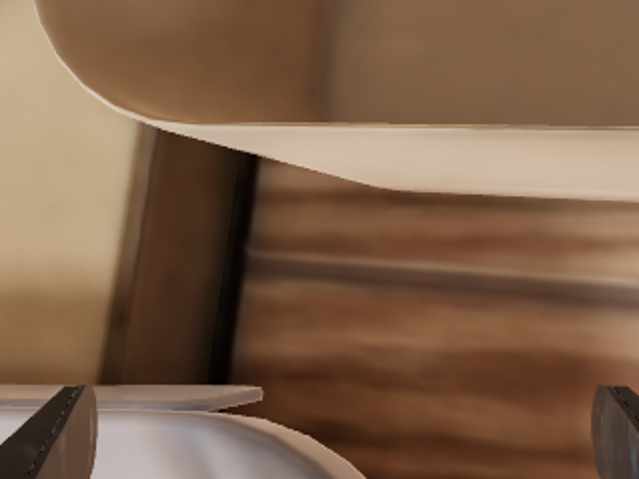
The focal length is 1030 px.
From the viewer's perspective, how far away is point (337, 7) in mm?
268

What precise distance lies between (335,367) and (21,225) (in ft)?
0.272

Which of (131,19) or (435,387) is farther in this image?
(435,387)

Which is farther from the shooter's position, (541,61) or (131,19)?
(541,61)

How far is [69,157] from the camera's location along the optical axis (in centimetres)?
24.4

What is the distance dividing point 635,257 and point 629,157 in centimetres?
8.2

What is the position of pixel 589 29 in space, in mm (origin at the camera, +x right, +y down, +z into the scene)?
(64, -49, 241)

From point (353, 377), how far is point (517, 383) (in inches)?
1.57

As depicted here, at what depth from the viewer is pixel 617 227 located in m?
0.233

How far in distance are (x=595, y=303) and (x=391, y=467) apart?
61 millimetres

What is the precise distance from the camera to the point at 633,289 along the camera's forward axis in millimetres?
229

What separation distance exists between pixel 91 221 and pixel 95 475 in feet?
0.237

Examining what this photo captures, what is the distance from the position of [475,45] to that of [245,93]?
6.0 centimetres

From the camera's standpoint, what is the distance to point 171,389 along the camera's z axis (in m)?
0.214

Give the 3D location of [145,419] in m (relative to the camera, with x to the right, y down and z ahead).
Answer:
(-0.030, 0.031, 0.182)

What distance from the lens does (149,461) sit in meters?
0.179

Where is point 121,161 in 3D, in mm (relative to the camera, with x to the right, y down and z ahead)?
(-46, -18, 237)

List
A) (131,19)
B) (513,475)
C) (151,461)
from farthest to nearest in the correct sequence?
1. (513,475)
2. (131,19)
3. (151,461)

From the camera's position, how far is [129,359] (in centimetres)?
23.2

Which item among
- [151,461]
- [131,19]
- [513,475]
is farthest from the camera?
[513,475]

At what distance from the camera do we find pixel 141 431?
0.594 ft

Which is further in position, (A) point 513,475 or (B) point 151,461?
(A) point 513,475

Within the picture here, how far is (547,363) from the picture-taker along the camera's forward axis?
0.234 meters
